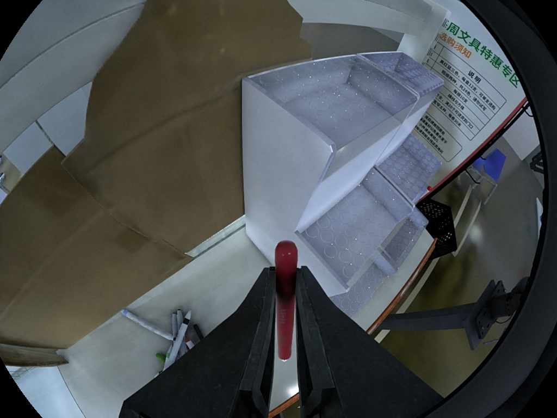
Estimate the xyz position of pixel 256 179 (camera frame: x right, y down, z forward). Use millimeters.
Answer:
(-22, -30, 215)

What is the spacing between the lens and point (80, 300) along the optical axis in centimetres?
18.5

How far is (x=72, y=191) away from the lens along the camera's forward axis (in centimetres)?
10.7

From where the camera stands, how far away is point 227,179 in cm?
23.4

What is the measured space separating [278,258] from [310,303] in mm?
26

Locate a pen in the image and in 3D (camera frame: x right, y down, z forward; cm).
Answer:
[286,311], at (0.4, 5.0, 10.0)

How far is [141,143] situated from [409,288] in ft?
5.537

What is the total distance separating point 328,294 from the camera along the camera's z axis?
239mm

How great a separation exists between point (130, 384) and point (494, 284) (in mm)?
940

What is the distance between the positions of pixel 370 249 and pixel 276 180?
0.158 metres

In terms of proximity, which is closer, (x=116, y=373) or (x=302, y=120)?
(x=302, y=120)

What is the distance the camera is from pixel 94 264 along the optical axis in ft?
0.559

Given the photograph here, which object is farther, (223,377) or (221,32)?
(221,32)

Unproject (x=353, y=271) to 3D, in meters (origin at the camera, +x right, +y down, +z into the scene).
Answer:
(0.089, 0.074, 0.240)

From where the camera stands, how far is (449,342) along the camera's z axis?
1.106 meters

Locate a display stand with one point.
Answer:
(297, 175)

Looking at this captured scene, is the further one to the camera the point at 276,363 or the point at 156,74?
the point at 276,363

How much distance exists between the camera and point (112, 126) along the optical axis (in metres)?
0.094

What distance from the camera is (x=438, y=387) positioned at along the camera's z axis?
929mm
